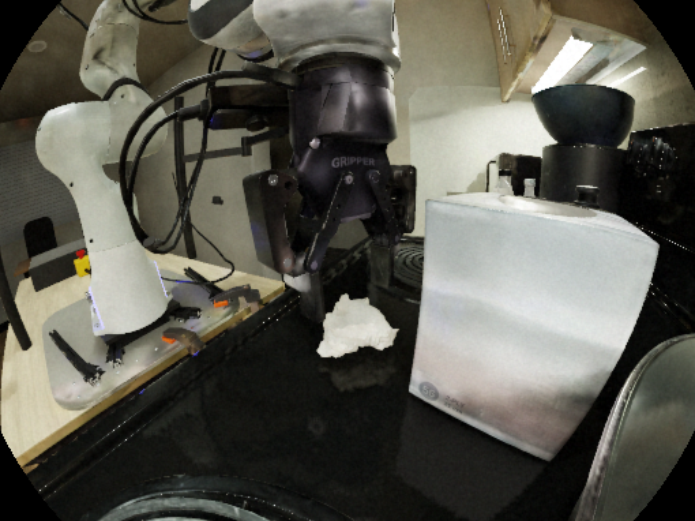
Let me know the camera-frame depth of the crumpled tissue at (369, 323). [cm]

20 centimetres

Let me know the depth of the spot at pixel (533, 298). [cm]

9 centimetres

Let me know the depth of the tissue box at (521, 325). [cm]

10 centimetres

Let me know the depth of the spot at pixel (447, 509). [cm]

8 centimetres

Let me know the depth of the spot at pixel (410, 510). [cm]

9 centimetres

